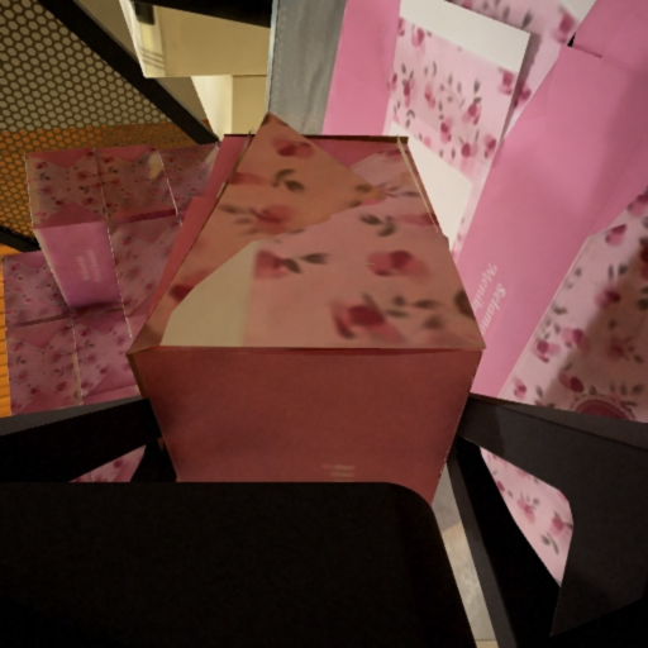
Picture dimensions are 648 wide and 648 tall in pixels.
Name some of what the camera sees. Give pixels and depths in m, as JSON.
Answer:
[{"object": "pink floral box", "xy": [366, 318], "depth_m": 0.098}]

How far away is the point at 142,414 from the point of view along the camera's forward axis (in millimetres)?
97

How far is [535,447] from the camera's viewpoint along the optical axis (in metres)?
0.07

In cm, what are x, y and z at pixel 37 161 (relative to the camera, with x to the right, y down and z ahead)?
(-31.6, -17.9, 51.5)

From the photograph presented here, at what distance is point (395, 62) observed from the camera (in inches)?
12.09

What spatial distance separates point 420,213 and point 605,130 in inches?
4.50

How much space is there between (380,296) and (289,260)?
25 millimetres

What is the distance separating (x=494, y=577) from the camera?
0.09m

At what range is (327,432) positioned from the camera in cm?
11.1

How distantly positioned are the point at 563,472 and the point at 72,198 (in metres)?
0.55

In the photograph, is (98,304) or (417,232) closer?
(417,232)

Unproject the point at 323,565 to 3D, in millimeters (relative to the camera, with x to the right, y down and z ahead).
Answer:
(0, 19, 36)

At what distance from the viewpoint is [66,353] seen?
0.56 meters

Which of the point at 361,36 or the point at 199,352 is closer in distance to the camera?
the point at 199,352

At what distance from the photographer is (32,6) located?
98.1 centimetres

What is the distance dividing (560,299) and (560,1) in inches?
5.06

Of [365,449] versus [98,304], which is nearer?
[365,449]

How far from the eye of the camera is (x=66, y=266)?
525 mm
